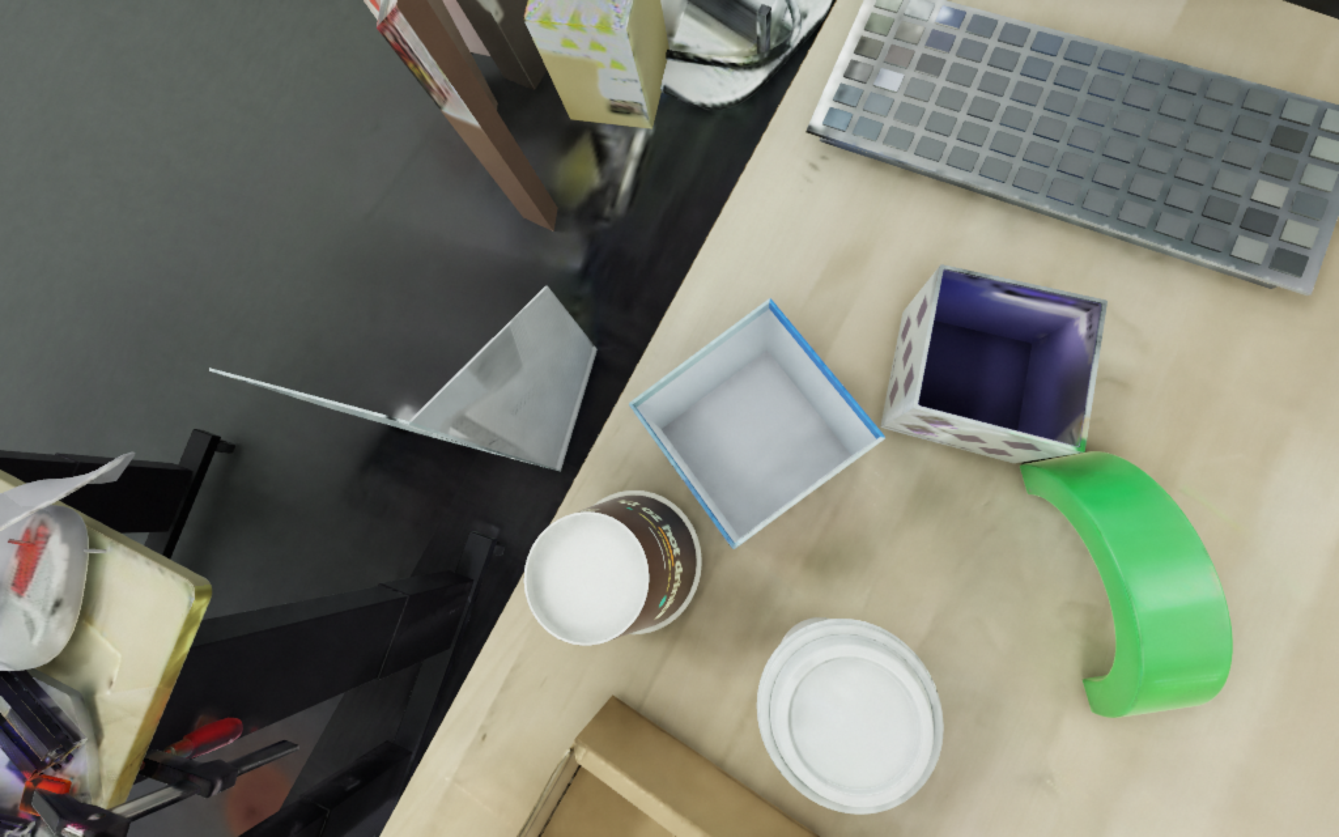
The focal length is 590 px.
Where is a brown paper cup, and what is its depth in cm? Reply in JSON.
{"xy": [606, 597], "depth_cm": 28.6}
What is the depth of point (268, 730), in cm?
131.1
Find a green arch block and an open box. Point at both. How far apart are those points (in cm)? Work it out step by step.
Green arch block: at (1172, 608), depth ≈ 27.5 cm
Open box: at (947, 365), depth ≈ 37.4 cm
Gap in the image plane ≈ 13.4 cm
Depth gap = 37.4 - 27.5 = 9.9 cm
Distance = √(gap in the image plane² + depth gap²) = √(13.4² + 9.9²) = 16.7 cm
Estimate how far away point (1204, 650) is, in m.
0.276
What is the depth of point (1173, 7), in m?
0.392
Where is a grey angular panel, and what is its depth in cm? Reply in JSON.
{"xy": [489, 407], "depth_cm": 97.3}
